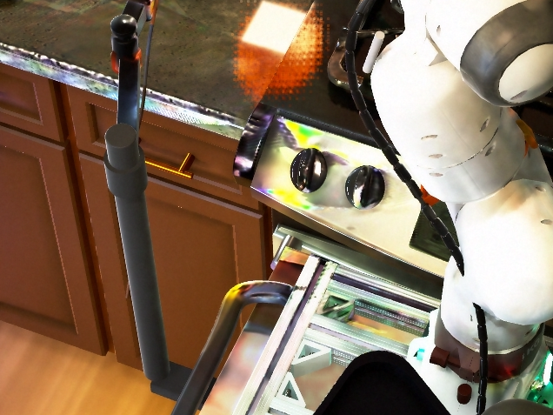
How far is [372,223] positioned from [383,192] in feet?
0.13

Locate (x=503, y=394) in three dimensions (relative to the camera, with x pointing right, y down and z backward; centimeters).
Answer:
(25.3, 20.8, -214.0)

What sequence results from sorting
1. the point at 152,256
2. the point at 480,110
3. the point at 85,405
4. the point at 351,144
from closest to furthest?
the point at 480,110 → the point at 152,256 → the point at 351,144 → the point at 85,405

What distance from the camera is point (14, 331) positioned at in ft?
10.87

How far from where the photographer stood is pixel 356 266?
2.52m

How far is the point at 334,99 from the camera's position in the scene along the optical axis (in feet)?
7.96

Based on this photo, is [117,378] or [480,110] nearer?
[480,110]

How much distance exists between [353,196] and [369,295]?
4.82 inches

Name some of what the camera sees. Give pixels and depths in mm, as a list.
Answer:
- stove knob (369, 184): 2360 mm

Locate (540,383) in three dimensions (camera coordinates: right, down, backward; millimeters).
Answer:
(299, 199, -2175)

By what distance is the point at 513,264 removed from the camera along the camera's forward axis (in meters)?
1.90

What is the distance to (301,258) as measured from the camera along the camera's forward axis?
2.41 m

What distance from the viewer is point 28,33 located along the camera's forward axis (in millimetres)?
2501

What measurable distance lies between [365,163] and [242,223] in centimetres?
30.5

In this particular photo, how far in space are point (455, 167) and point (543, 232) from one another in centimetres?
15.4

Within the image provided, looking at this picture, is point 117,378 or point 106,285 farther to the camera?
point 117,378

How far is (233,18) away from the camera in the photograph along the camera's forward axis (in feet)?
8.22

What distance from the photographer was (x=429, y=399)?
2.02 meters
